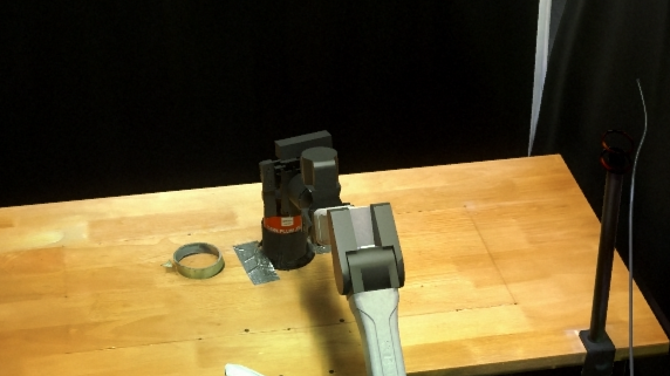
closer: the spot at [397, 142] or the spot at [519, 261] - the spot at [519, 261]
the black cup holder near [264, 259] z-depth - 2.61 m
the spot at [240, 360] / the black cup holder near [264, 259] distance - 0.27 m
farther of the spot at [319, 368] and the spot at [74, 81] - the spot at [74, 81]
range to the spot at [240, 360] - 2.39 m
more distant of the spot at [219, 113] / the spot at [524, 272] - the spot at [219, 113]
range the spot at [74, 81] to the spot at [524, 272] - 0.98 m
